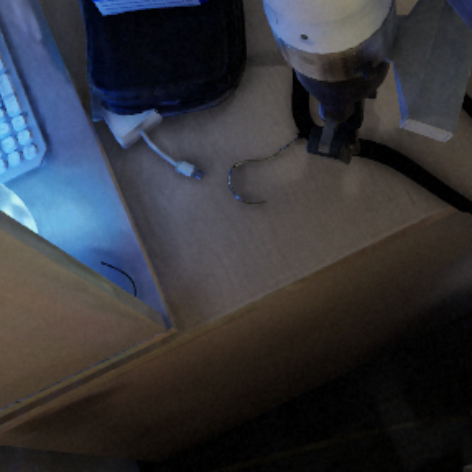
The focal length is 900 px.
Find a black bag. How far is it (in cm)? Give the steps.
Pixel: (183, 68)
Opposite edges: (87, 60), (246, 52)
Size in pixels = √((246 − 87)² + (60 − 52)²) = 159 px
Real size ≈ 15.5 cm
Distance from the camera = focal length × real size / size in pixels = 900 × 15.5 / 159 = 87.7 cm
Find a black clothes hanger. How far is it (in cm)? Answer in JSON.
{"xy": [428, 178], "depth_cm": 83.3}
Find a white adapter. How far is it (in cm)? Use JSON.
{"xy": [134, 125], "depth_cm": 87.3}
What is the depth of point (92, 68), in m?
0.87
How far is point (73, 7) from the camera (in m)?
0.95
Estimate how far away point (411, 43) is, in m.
0.63
